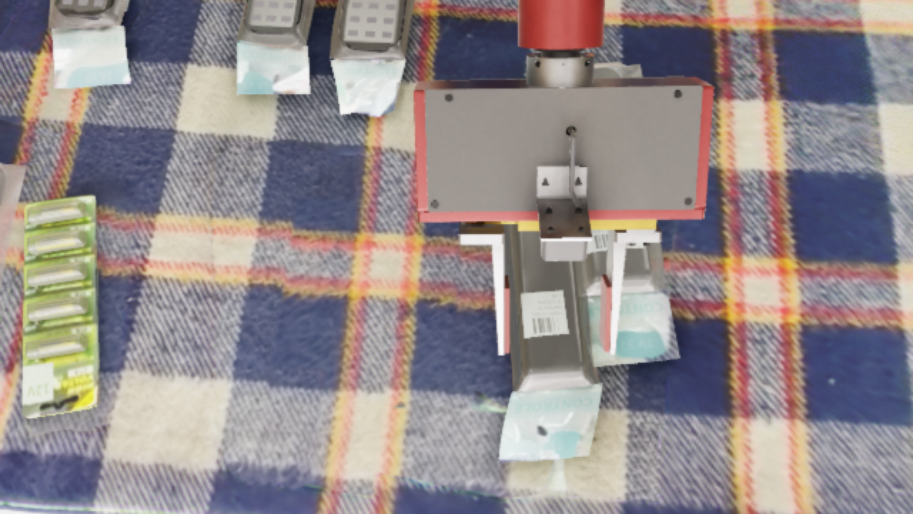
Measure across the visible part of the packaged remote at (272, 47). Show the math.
Actual size ≈ 5.2 cm
Opposite edges: (236, 47), (307, 47)
Size in pixels = 307 - 236 = 71 px
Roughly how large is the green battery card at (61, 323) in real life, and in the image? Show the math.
Actual size ≈ 14.6 cm
Opposite edges: (61, 198), (61, 412)
Size in pixels = 412 - 198 = 214 px
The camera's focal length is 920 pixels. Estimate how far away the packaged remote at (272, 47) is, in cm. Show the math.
Depth = focal length · actual size / size in pixels = 920 · 5.2 / 71 = 67.4 cm
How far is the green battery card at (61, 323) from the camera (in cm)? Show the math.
Depth = focal length · actual size / size in pixels = 920 · 14.6 / 214 = 62.8 cm
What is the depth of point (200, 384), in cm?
59.2
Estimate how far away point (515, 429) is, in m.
0.563
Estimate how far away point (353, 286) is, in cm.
61.5
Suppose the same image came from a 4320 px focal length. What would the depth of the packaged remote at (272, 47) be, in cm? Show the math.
Depth = focal length · actual size / size in pixels = 4320 · 5.2 / 71 = 316.4 cm
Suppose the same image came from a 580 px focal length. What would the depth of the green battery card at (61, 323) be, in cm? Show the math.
Depth = focal length · actual size / size in pixels = 580 · 14.6 / 214 = 39.6 cm
